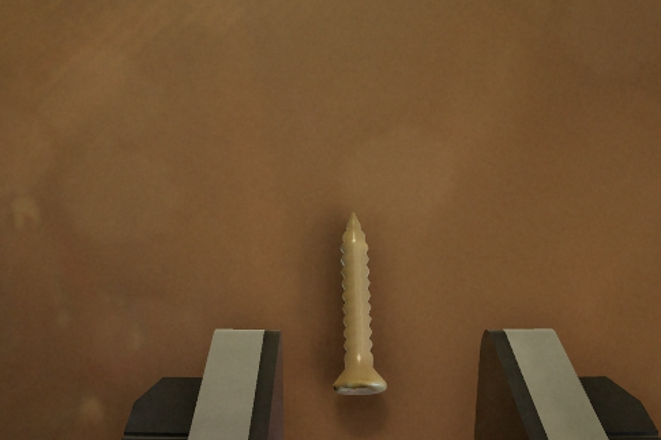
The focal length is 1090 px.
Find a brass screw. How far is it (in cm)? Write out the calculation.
Position in the image: (361, 367)
Endpoints: (359, 222), (359, 395)
Apparent span = 395 − 222 = 173 px
Physical span ≈ 2.4 cm
Depth = focal length × physical span ÷ apparent span = 1090 × 2.4 ÷ 173 = 15.1 cm
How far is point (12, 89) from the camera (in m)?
0.156
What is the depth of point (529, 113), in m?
0.155
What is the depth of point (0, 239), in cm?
15.1
